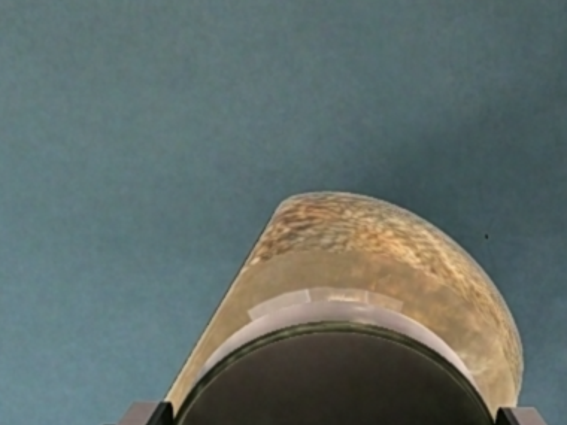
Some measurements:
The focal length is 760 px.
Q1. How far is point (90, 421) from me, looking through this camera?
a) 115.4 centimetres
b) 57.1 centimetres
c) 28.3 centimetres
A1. c)

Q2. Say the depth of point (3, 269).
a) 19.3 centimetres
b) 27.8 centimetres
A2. b)

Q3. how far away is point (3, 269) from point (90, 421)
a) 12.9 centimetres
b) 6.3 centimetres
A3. b)

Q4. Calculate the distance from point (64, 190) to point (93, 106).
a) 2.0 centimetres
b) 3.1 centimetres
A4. b)

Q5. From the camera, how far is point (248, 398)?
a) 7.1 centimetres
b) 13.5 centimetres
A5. b)

